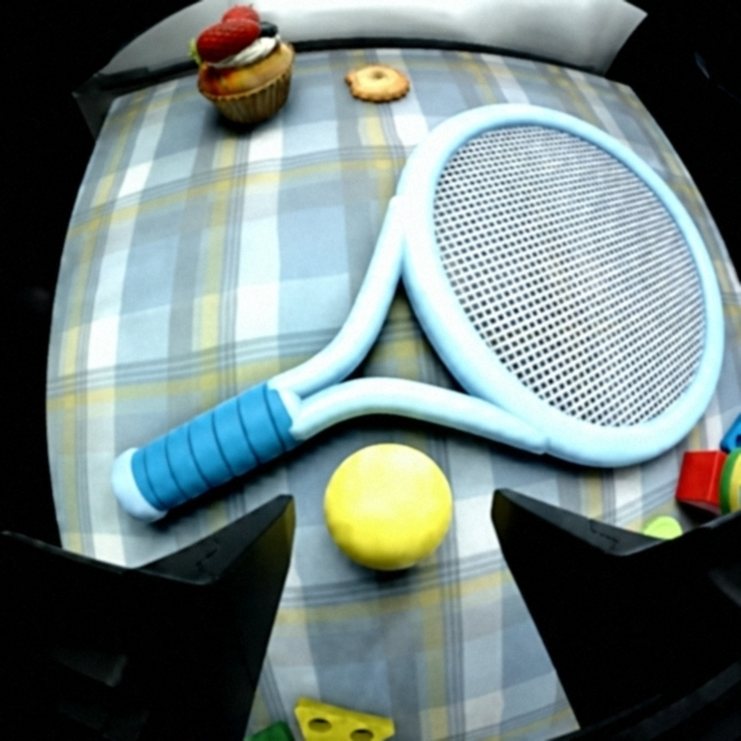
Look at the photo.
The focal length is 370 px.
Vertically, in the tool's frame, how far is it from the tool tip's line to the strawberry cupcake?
21.2 centimetres up
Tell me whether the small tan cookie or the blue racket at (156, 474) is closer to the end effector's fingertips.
the blue racket
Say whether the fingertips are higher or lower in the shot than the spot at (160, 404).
lower
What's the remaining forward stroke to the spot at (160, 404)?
5.9 centimetres
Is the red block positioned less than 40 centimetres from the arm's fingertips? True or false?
true
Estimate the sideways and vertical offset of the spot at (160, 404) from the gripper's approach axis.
10.5 centimetres left, 1.7 centimetres up
